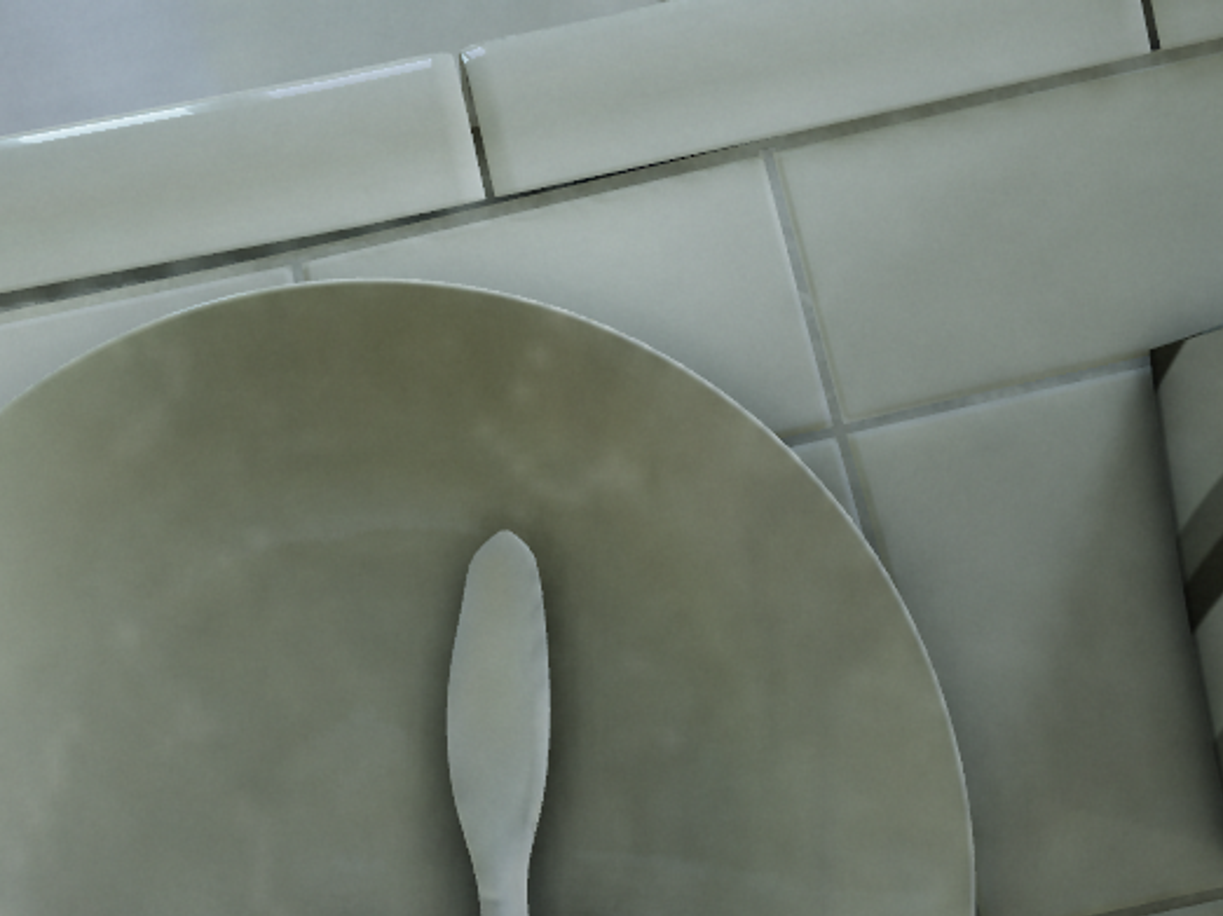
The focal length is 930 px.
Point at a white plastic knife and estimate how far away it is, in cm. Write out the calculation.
Pixel: (500, 846)
Edges: (455, 801), (540, 801)
Apparent span = 540 - 455 = 85 px
Actual span ≈ 1.7 cm
Distance = focal length × actual span / apparent span = 930 × 1.7 / 85 = 18.6 cm
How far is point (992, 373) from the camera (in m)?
0.20
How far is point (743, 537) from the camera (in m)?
0.18
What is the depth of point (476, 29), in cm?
122.9
